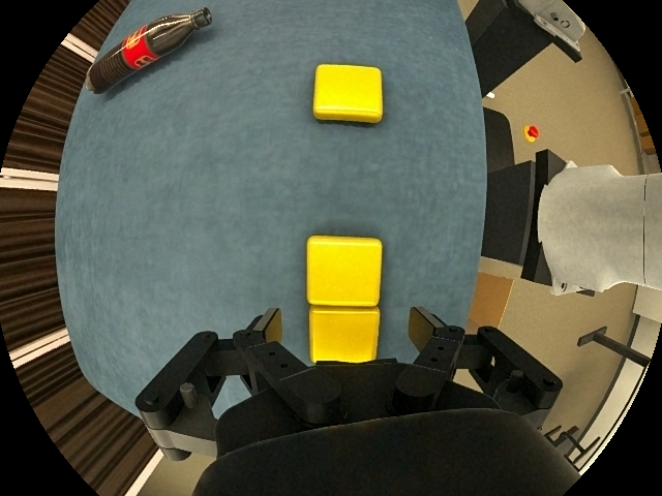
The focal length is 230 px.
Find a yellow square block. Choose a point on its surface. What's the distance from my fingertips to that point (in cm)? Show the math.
Where the fingertips would meet: at (346, 320), depth ≈ 14.8 cm
Yellow square block: at (351, 279), depth ≈ 20.6 cm
Ahead = object depth - fingertip depth = 20.6 - 14.8 = 5.8 cm
Right of the fingertips ≈ 0.8 cm
Down from the fingertips ≈ -1.9 cm
Distance = √(ahead² + right² + down²) = √(5.8² + 0.8² + (-1.9)²) = 6.2 cm
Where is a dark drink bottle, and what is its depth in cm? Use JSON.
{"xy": [174, 38], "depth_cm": 16.7}
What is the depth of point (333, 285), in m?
0.206
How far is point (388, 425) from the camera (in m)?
0.022
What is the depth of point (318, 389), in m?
0.052
